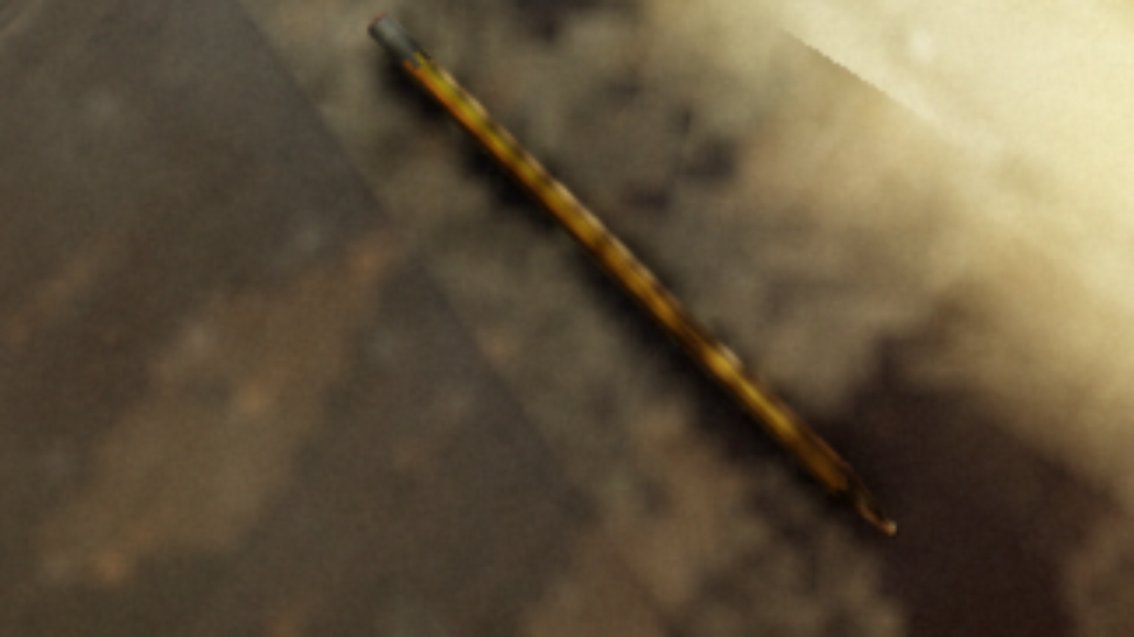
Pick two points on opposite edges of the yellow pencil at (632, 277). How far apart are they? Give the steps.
True span ≈ 17.5 cm
Edges: (371, 21), (895, 535)
Span in pixels = √((895 − 371)² + (535 − 21)²) = 734 px
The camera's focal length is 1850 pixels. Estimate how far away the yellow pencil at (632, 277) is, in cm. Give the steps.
Distance from the camera = focal length × true span ÷ span in pixels = 1850 × 17.5 ÷ 734 = 44.1 cm
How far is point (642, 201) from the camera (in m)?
0.443
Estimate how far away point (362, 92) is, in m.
0.449
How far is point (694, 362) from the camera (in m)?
0.427
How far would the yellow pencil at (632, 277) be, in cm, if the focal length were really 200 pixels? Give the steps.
Distance from the camera = focal length × true span ÷ span in pixels = 200 × 17.5 ÷ 734 = 4.8 cm
